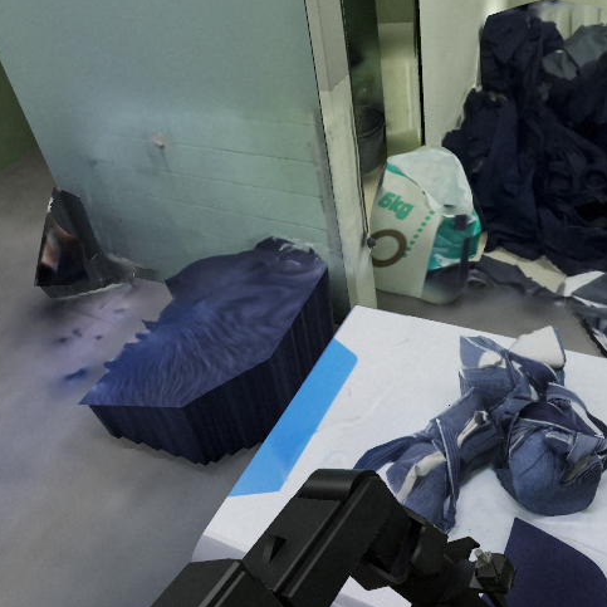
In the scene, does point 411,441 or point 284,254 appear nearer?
point 411,441

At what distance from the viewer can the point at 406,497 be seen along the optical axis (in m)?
0.793

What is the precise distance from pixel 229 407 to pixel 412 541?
1226mm

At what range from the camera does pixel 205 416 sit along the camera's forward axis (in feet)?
5.903

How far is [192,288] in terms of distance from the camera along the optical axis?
204.5 centimetres

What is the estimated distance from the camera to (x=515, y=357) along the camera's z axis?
0.894m

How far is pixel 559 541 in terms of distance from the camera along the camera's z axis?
2.535 ft

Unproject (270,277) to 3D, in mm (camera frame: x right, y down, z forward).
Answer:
(-98, -79, 2012)

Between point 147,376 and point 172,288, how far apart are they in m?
0.301

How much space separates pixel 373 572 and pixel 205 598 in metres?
0.195

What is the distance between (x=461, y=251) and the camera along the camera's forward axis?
2.100m

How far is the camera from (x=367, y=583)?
62.5 cm

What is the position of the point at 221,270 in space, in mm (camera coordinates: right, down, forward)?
(-255, -102, 2088)

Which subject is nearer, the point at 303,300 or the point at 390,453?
the point at 390,453

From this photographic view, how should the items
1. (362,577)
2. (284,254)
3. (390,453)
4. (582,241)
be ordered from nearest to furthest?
(362,577), (390,453), (284,254), (582,241)

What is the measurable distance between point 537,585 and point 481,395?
0.794 feet

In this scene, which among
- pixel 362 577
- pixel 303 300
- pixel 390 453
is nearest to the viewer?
pixel 362 577

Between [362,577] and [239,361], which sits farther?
[239,361]

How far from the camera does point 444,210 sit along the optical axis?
2.287 meters

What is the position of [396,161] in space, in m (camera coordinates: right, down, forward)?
(0.297, -0.451, 2.102)

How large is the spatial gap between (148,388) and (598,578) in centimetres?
137.5

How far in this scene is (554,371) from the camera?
35.22 inches

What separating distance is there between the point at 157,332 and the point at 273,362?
46.6cm
